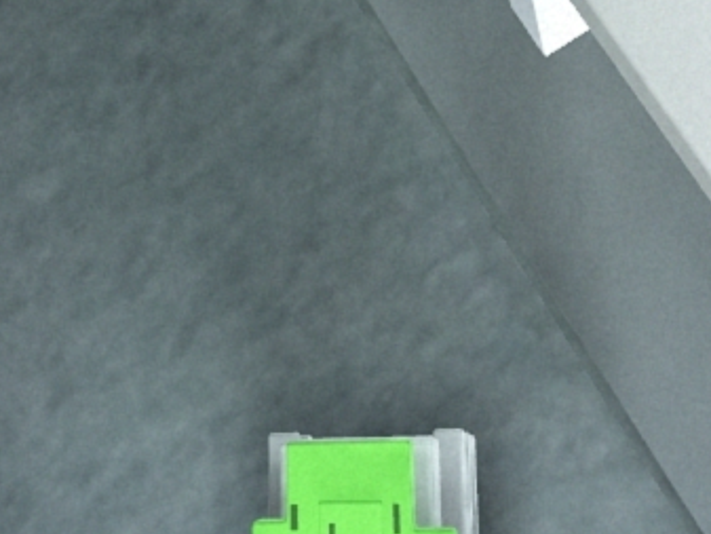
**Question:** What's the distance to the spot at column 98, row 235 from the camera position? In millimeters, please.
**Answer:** approx. 210 millimeters

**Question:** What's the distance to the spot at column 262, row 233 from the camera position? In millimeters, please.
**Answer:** approx. 202 millimeters

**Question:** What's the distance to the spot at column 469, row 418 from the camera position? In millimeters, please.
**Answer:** approx. 188 millimeters

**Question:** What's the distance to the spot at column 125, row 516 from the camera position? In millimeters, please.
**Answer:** approx. 200 millimeters

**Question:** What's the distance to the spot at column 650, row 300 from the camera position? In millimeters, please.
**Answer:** approx. 898 millimeters

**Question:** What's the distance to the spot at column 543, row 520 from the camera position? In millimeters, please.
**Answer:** approx. 182 millimeters

